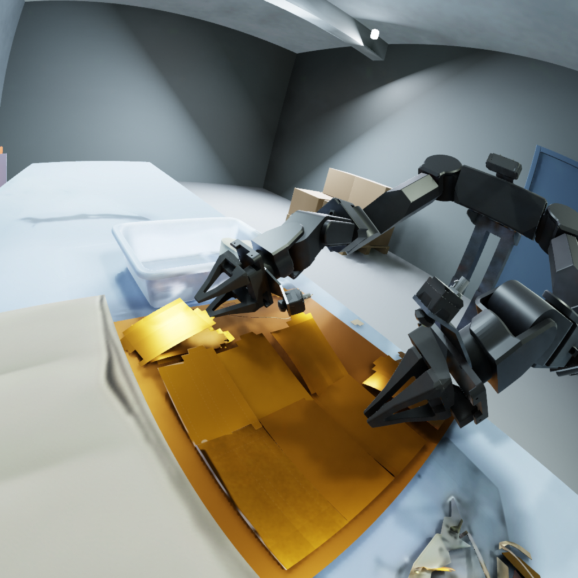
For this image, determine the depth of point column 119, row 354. About 183 millimeters
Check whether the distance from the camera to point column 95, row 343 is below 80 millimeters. No
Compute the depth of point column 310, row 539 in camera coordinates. About 200 millimeters
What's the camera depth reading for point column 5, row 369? About 128 millimeters
